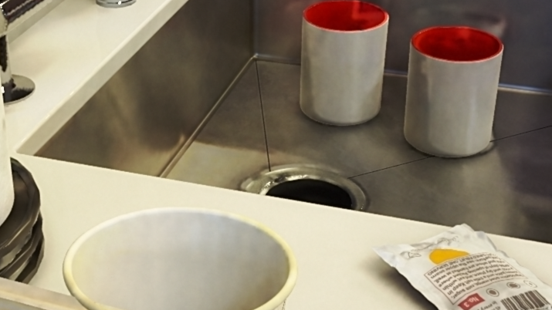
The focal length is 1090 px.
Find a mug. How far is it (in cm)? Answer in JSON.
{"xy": [347, 33], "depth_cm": 106.9}
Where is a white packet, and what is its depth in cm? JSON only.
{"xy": [465, 285], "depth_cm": 57.7}
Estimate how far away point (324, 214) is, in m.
0.666
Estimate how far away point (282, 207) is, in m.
0.676
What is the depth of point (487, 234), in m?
0.641
